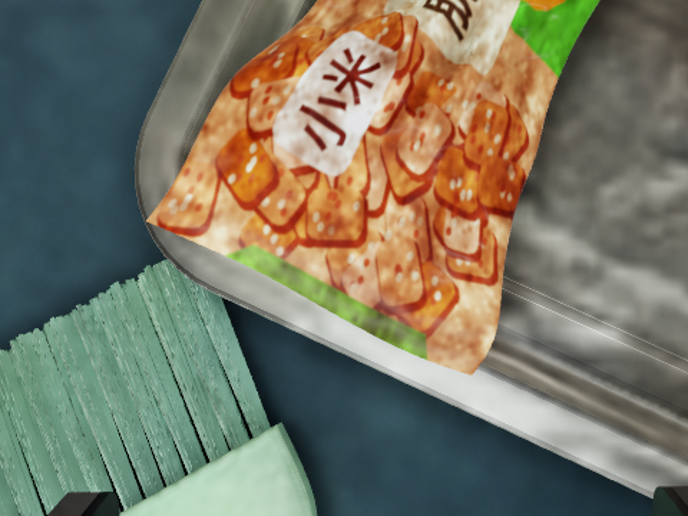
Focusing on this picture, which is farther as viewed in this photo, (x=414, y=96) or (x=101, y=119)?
(x=101, y=119)

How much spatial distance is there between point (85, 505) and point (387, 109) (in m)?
0.14

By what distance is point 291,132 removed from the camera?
0.790 feet

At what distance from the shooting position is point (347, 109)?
23.8 centimetres

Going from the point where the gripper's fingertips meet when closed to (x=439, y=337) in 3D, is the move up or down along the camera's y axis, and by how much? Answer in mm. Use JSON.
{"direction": "up", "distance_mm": 23}

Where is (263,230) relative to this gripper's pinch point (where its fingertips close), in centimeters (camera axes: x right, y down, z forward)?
(-3.0, -5.3, 10.3)

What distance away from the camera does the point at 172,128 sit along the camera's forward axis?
0.26 metres

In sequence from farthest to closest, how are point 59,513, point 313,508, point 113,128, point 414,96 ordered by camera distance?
point 113,128
point 313,508
point 414,96
point 59,513

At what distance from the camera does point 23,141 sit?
28.5 centimetres

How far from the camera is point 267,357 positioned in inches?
10.76

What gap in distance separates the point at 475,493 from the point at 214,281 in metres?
0.10

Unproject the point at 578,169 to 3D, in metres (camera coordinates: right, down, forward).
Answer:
(0.070, -0.026, 0.266)

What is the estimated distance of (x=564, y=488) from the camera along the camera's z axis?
263mm

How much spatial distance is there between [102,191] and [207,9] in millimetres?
65

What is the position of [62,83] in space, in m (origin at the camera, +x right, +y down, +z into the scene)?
(-0.088, -0.054, 0.285)

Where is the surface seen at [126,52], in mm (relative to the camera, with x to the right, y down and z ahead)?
(-68, -64, 284)

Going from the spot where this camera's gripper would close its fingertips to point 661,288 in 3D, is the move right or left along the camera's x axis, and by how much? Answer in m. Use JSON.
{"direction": "right", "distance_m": 0.087}

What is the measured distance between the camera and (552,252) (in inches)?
10.44

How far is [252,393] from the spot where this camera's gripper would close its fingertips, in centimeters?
11.9

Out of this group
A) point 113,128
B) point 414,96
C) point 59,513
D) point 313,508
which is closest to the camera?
point 59,513

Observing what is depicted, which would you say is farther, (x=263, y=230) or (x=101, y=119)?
(x=101, y=119)

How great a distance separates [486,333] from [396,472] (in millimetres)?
53

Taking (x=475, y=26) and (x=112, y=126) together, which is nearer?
(x=475, y=26)

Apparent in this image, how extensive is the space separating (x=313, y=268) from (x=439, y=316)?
38mm

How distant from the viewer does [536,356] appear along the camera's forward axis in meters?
0.26

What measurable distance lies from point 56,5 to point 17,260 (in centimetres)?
8.1

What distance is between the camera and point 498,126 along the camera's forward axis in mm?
235
